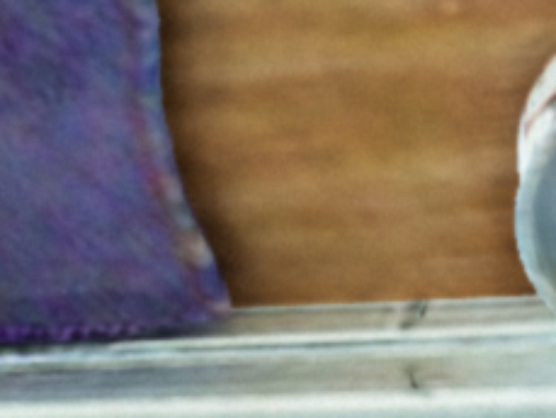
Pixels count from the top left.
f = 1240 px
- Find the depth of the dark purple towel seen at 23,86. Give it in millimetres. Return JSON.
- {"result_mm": 268}
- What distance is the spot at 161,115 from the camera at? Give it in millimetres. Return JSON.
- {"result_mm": 269}
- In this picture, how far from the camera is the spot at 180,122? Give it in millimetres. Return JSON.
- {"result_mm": 279}
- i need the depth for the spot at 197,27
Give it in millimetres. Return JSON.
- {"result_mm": 267}
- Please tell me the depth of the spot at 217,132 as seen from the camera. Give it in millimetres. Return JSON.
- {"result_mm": 279}
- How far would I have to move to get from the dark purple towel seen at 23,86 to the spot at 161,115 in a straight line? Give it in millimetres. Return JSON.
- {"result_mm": 30}
